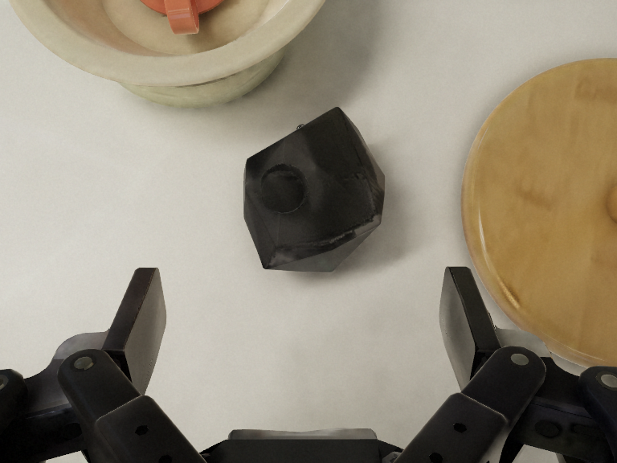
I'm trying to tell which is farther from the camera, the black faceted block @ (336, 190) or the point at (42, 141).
The point at (42, 141) lies farther out.
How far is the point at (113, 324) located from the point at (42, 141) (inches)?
I'd say 7.7 in.
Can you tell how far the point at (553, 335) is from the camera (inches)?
Close to 10.8 in.
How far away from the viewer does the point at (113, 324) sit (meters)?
0.147 m or so.
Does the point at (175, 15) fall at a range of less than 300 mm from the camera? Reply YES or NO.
YES
